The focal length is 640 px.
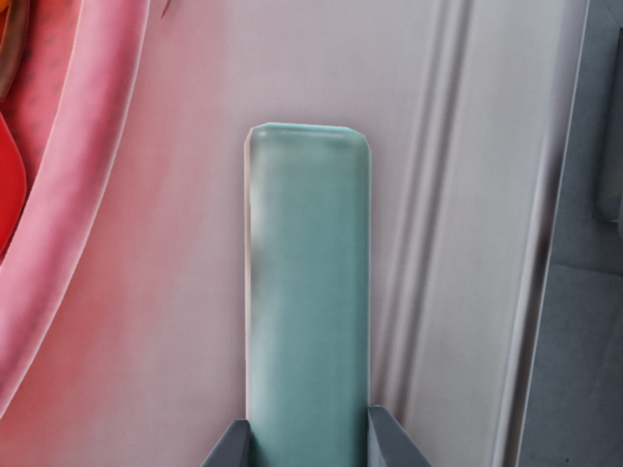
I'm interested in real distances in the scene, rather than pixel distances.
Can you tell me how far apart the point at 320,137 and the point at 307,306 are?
29mm

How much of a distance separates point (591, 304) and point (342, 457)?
1.075 ft

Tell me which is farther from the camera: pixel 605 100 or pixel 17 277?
pixel 605 100

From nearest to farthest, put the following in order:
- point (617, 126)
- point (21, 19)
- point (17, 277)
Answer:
point (17, 277), point (21, 19), point (617, 126)

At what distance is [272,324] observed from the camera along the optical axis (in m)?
0.106

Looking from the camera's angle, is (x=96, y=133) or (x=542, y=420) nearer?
(x=96, y=133)

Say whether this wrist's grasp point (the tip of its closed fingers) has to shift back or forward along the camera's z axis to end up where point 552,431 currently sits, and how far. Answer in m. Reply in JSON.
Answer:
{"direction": "forward", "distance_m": 0.269}

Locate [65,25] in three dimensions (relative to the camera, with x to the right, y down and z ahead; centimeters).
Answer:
(-5.0, -4.2, 13.0)

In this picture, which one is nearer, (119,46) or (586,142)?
(119,46)

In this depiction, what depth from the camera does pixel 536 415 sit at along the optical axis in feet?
1.258

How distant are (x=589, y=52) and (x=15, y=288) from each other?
39.5cm

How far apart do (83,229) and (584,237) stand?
0.359 metres

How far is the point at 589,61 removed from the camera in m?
0.399

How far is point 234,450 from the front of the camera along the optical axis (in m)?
0.097

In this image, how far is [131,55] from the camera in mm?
97

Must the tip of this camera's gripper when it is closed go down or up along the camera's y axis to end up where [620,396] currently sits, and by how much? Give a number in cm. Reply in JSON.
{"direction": "down", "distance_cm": 6.2}

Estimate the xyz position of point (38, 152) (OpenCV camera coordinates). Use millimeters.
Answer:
(-55, -16, 128)

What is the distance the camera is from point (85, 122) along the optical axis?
94 mm

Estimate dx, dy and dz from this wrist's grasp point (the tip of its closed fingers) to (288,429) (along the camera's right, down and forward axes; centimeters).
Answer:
(-0.3, -0.4, -0.8)

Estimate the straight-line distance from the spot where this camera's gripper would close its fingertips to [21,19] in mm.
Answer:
103

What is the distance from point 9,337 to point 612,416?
14.98 inches

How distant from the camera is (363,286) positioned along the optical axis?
4.27 inches

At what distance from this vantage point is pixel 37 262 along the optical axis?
0.305 ft

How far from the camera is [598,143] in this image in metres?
0.397

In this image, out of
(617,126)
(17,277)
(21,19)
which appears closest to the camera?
(17,277)

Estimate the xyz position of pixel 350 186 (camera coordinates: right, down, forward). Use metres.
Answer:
(0.007, -0.008, 0.108)

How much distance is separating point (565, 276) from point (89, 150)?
35.2cm
